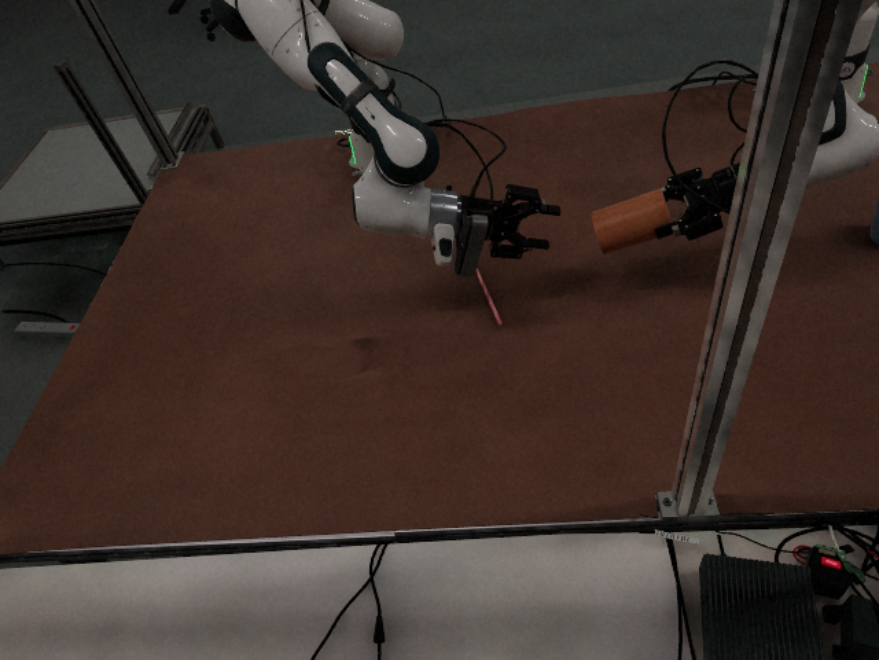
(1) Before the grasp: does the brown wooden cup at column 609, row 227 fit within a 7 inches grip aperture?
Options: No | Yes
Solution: Yes
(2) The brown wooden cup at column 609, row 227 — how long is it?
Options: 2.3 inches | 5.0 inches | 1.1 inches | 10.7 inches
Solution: 5.0 inches
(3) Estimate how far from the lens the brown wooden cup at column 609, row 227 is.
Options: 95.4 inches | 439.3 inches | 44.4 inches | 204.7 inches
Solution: 44.4 inches
